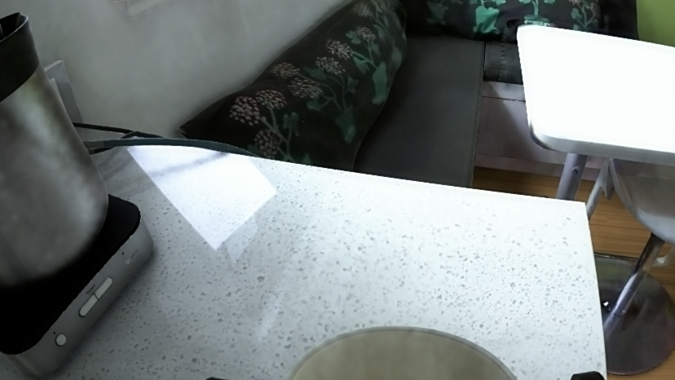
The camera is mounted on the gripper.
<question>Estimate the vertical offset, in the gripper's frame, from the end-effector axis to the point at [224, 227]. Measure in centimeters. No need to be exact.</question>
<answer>10 centimeters down</answer>
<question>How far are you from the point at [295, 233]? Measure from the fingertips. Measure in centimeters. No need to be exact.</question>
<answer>27 centimeters</answer>
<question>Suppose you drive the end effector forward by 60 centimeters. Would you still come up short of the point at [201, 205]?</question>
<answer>no</answer>
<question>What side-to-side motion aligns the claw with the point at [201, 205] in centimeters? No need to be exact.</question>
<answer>17 centimeters to the left</answer>
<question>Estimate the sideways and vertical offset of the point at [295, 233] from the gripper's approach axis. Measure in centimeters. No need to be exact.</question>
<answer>8 centimeters to the left / 10 centimeters down</answer>
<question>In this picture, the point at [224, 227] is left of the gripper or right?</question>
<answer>left</answer>
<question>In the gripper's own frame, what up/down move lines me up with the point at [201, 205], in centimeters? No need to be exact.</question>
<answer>10 centimeters down</answer>
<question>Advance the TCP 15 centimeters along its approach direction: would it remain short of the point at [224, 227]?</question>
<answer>yes</answer>
